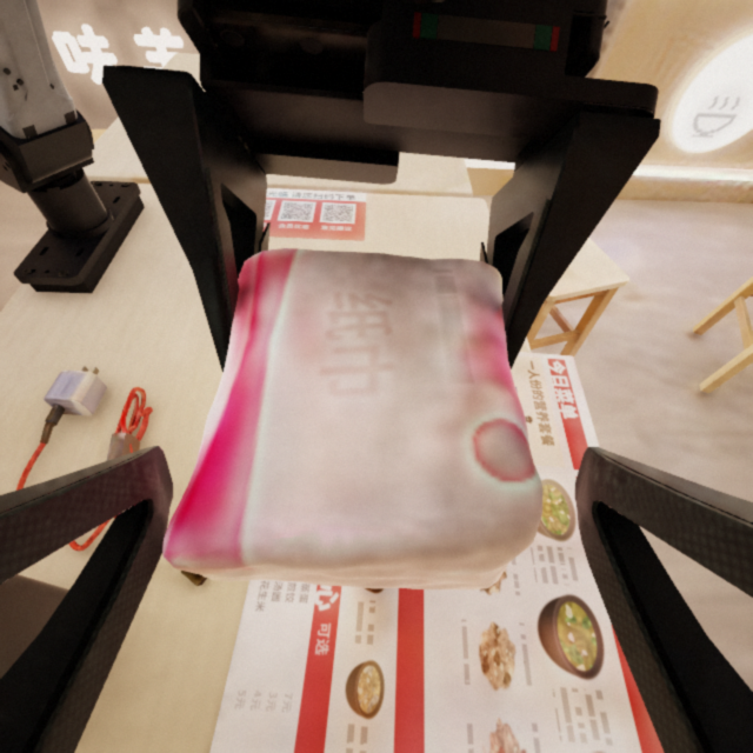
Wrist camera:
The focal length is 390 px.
- fingertips to the spot at pixel (293,148): left 2.7 cm, then up 7.2 cm, then forward 8.5 cm
- fingertips to the spot at pixel (215,170): left 4.2 cm, then up 6.4 cm, then forward 4.7 cm
- fingertips to the spot at pixel (333,598): left 3.0 cm, then down 21.0 cm, then forward 11.6 cm
- the charger plug located at (74,398) lateral position vs fingertips: left 26.3 cm
- fingertips → the red charging cable located at (130,445): 31.7 cm
